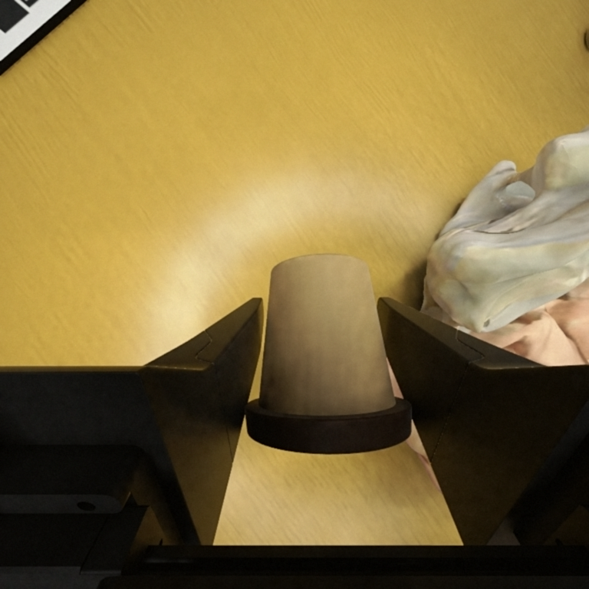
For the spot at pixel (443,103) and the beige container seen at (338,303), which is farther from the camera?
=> the spot at pixel (443,103)
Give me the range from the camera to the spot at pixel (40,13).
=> ~0.176 m
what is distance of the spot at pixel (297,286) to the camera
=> ~0.081 m
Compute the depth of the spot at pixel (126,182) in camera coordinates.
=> ~0.183 m
